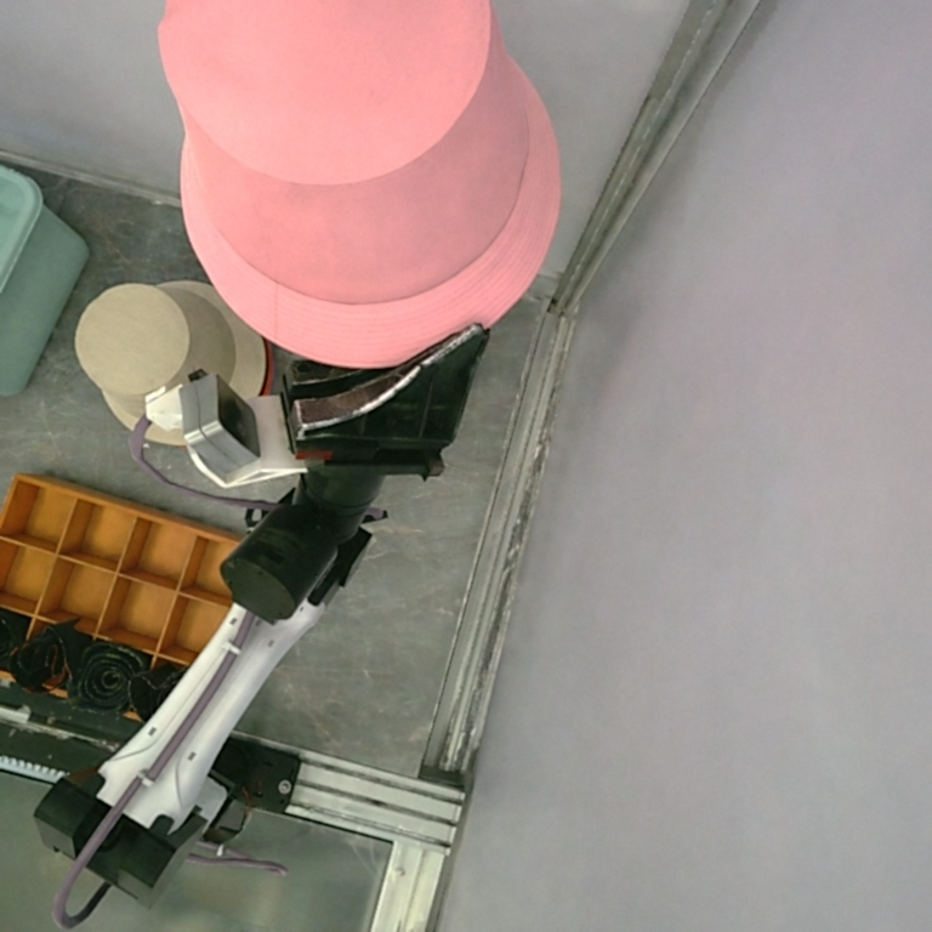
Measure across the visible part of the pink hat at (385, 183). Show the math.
Real size ≈ 21.6 cm
Endpoints: (181, 183), (560, 183)
Apparent size = 560 - 181 = 379 px
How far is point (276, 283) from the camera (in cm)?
30.1
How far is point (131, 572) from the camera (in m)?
0.775
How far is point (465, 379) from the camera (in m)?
0.349
